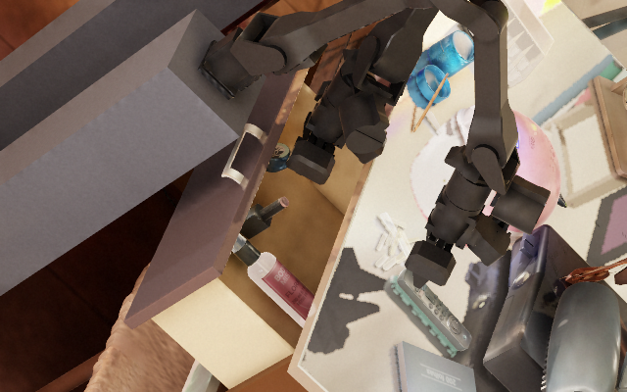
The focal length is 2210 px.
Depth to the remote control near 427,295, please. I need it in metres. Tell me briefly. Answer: The camera sees the remote control near 427,295 at a depth of 3.10 m.
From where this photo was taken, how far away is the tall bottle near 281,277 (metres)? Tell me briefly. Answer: The tall bottle near 281,277 lies at roughly 3.15 m from the camera.
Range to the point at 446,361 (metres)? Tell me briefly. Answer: In camera coordinates, the point at 446,361 has a depth of 3.07 m.
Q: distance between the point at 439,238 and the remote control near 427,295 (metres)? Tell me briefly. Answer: Straight-line distance, the point at 439,238 to the remote control near 427,295: 0.13 m.
